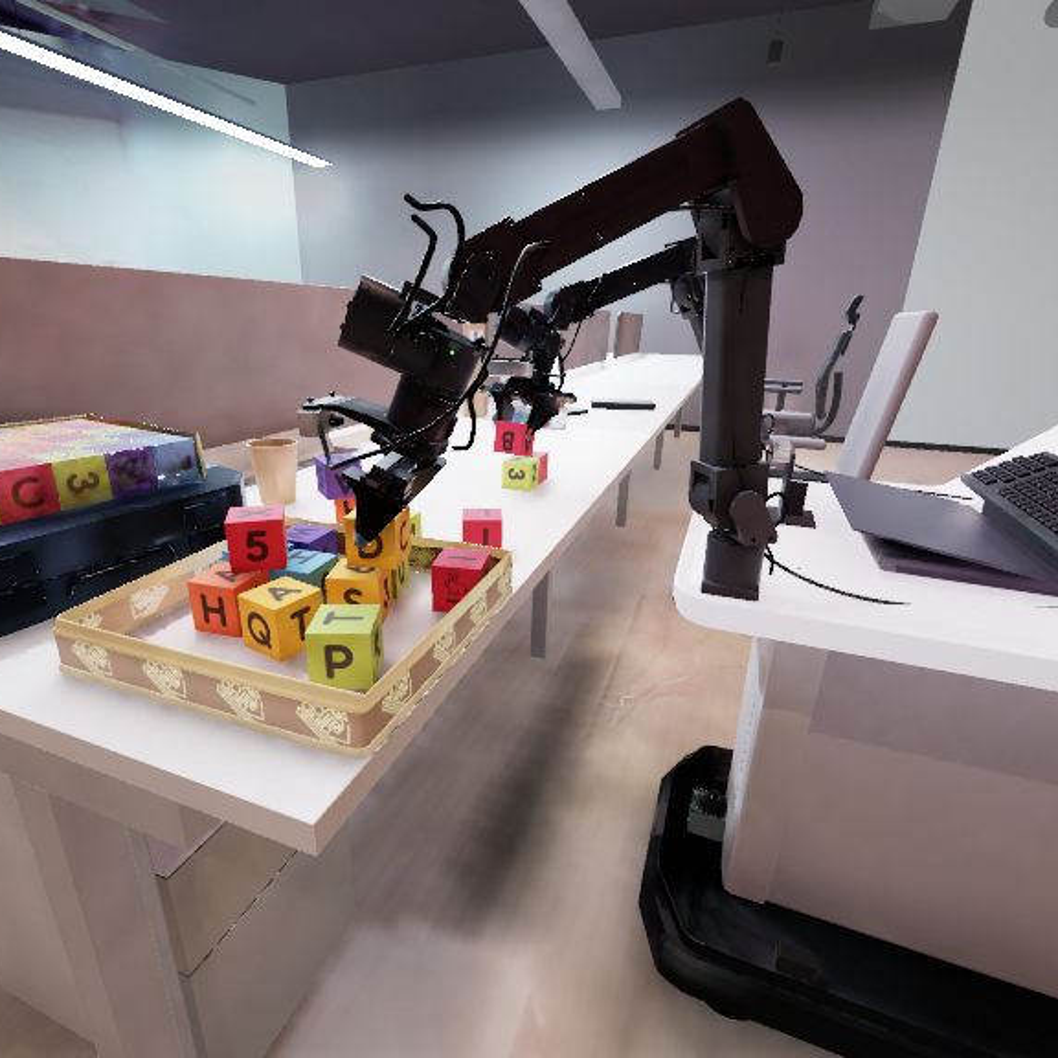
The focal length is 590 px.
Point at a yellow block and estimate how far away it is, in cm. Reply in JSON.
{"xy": [294, 607], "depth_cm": 50.6}
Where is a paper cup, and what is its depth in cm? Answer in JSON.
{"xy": [269, 452], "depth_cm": 88.7}
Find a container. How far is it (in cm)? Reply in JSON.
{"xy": [287, 702], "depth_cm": 40.6}
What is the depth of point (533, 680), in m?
1.793
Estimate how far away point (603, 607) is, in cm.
226.2
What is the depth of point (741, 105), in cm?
46.7
